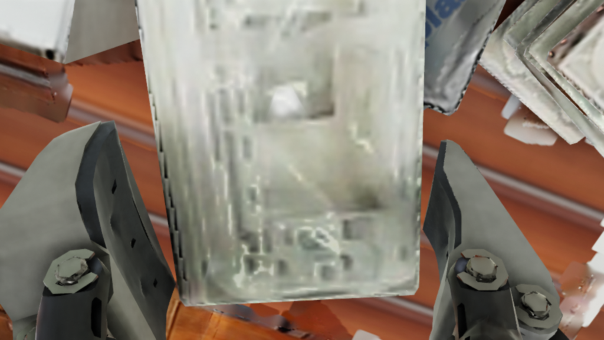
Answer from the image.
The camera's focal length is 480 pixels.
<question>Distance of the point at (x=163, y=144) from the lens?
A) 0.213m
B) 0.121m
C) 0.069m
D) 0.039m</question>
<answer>B)</answer>
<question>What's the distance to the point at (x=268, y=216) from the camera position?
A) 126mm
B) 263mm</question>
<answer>A)</answer>
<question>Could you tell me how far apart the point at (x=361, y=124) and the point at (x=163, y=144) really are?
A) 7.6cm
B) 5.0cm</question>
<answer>B)</answer>
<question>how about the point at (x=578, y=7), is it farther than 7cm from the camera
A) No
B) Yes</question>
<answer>B)</answer>
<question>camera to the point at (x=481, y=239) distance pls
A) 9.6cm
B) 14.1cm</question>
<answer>A)</answer>
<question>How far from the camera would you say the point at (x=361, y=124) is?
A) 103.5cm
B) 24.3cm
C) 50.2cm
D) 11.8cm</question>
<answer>D)</answer>
